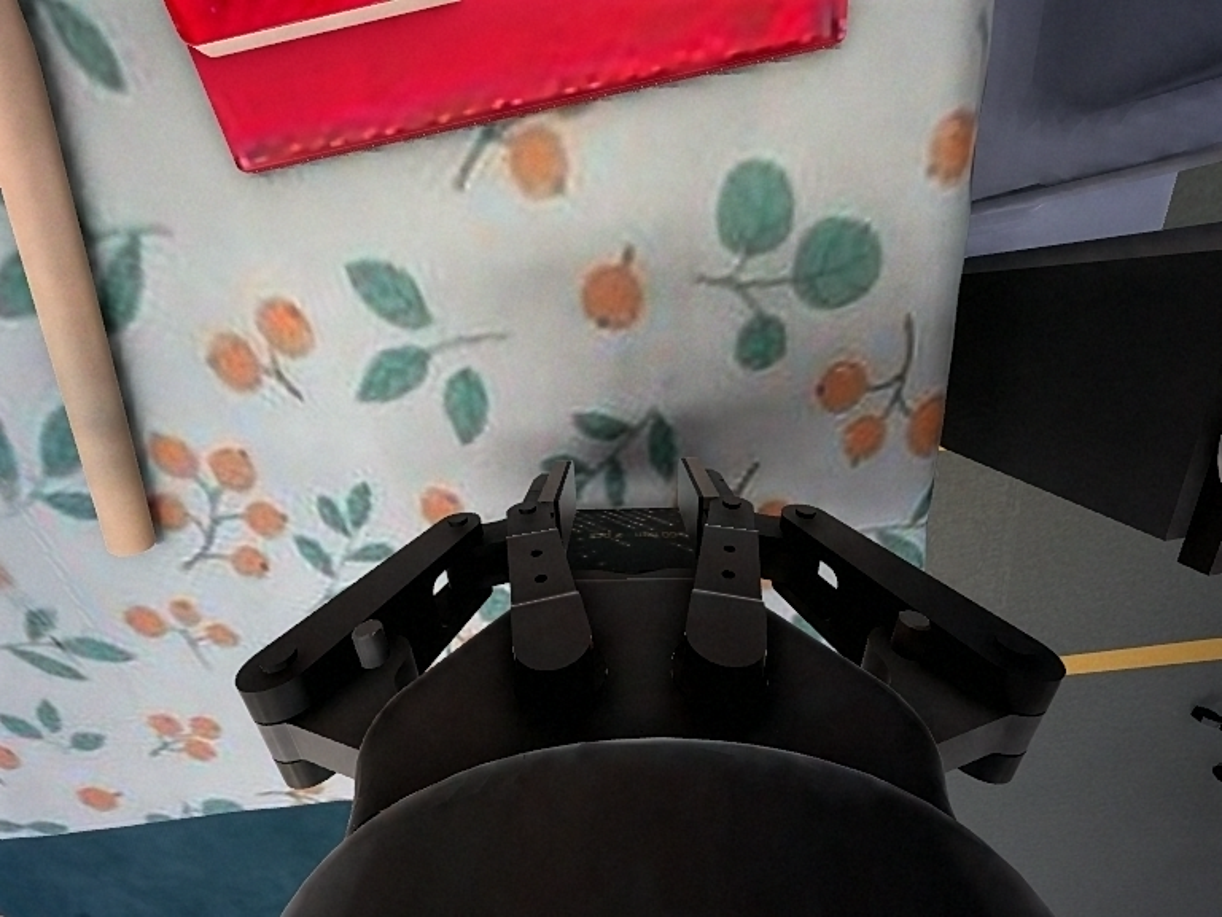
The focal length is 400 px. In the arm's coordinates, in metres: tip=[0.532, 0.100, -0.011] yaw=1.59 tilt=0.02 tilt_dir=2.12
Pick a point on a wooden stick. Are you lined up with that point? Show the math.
Wooden stick: at (80, 336)
Spot straight below the gripper: (623, 455)
Offset right in the picture: about -0.212 m
Offset up in the picture: about 0.063 m
Picture right, in the arm's axes = (cos(yaw), sin(yaw)) = (cos(1.59), sin(1.59)) = (-0.019, 1.000)
Picture up, in the arm's axes = (-sin(yaw), cos(yaw)) = (-1.000, -0.019)
Move = offset right * picture right + offset up * picture up = -0.212 * (-0.019, 1.000) + 0.063 * (-1.000, -0.019) = (-0.059, -0.213) m
Goal = tip + move = (0.532, 0.100) + (-0.059, -0.213) = (0.473, -0.113) m
Distance to move = sqrt((-0.059)^2 + (-0.213)^2) = 0.221 m
Lined up (within 0.02 m)? 0.221 >= 0.02, so no
